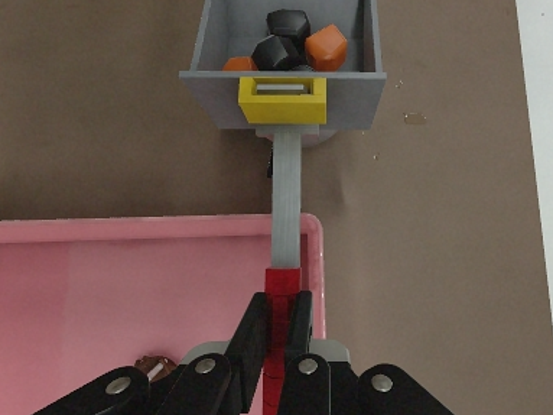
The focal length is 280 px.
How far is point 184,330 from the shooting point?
0.288 meters

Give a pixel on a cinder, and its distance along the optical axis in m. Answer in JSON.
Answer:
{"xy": [322, 51], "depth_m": 0.139}

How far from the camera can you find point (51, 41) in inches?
13.85

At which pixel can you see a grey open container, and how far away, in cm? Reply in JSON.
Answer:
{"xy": [227, 39], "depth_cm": 16.5}

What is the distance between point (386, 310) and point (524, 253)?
16.2 centimetres

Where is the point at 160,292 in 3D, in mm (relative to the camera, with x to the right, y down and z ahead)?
(-101, 83, 296)

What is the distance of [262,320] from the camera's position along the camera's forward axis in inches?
4.16

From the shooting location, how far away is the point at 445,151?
0.276m

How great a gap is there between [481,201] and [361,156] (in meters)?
0.139

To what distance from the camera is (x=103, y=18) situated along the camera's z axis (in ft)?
1.142

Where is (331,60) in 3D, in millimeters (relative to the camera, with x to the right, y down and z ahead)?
(31, -75, 140)

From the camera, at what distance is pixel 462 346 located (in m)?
0.250

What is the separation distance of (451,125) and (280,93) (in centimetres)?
26.0

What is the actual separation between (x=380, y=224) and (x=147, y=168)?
0.246m

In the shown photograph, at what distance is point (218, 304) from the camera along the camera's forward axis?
0.286m

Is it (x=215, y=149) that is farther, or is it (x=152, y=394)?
(x=215, y=149)

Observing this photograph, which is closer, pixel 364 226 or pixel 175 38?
pixel 364 226

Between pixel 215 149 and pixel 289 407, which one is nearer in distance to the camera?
pixel 289 407

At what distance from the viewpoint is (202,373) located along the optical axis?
0.246ft
